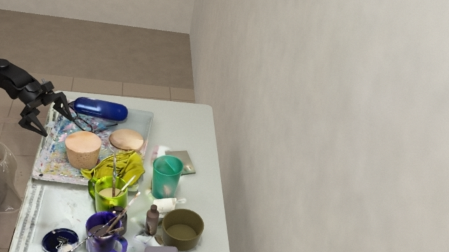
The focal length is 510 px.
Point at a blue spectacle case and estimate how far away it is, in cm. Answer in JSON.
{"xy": [80, 105], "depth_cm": 168.6}
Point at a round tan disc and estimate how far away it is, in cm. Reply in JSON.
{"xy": [123, 140], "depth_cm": 163.5}
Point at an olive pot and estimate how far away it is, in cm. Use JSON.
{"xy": [185, 236], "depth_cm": 141.7}
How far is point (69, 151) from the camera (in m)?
1.476
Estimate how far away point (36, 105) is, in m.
1.525
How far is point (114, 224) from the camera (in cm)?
129.5
